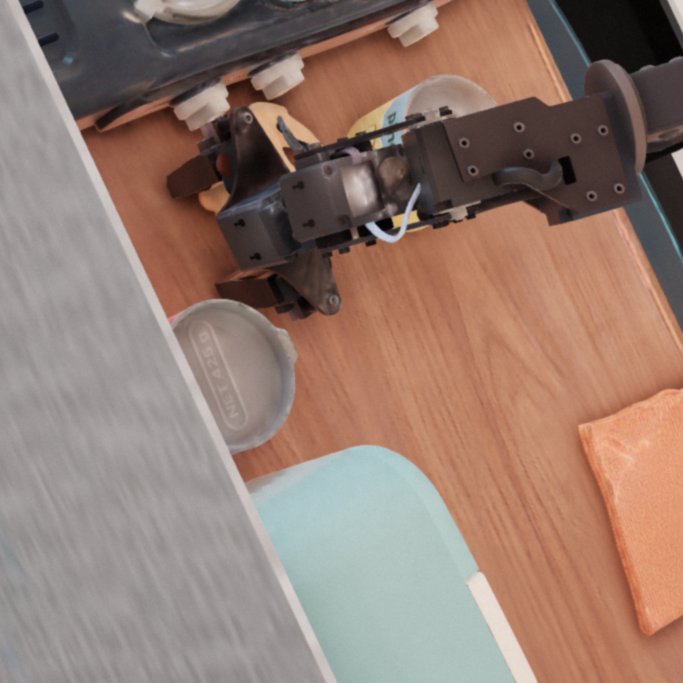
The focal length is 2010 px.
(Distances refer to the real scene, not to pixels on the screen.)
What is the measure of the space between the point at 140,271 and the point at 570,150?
19.9cm

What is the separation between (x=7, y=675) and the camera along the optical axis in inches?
35.64

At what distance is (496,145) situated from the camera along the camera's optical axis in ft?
2.606

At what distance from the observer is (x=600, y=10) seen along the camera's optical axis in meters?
1.384

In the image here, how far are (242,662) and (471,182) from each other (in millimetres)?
208

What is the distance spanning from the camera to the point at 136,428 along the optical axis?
2.405ft

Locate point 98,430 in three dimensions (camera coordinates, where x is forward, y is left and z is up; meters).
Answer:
(0.755, 0.092, -0.034)

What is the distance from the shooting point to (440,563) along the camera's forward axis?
2.605ft

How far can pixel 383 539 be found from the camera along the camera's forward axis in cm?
78.2

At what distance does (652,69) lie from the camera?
0.814 m

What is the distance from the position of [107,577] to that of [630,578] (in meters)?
0.342

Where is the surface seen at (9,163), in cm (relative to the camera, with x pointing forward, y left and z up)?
(73.1, 12.2, 6.5)

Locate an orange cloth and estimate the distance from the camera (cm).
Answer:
(675, 481), 106.2 cm

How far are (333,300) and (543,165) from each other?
14.3 centimetres

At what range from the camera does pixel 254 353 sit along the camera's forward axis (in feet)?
2.826
